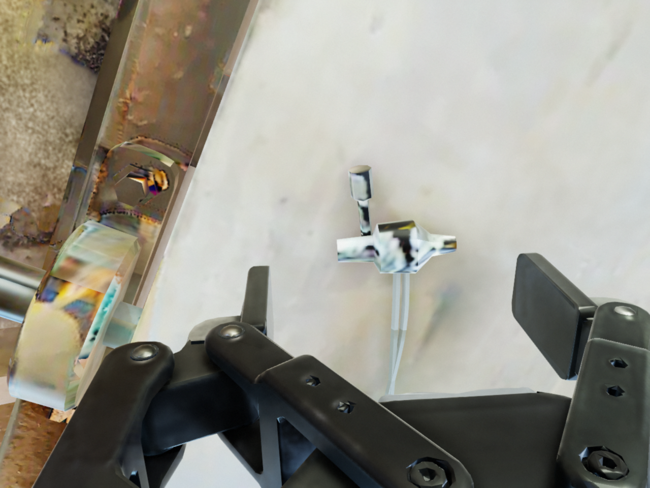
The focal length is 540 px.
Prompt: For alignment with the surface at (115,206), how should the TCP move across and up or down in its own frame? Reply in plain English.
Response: To line the gripper up with the surface at (115,206) in its own frame, it should move 0.137 meters to the left and 0.023 meters down.

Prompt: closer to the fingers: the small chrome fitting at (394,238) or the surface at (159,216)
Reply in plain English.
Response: If you compare the small chrome fitting at (394,238) and the surface at (159,216), the one nearest the gripper jaws is the small chrome fitting at (394,238).

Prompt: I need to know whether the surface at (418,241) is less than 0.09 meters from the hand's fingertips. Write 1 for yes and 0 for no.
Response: 1

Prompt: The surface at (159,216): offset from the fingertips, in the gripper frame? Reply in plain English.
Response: The TCP reaches the surface at (159,216) after a tool-frame translation of 0.112 meters to the left, 0.030 meters down and 0.154 meters forward.

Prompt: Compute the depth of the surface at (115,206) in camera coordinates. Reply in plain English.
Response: Seen from the camera, the surface at (115,206) lies at a depth of 0.318 meters.

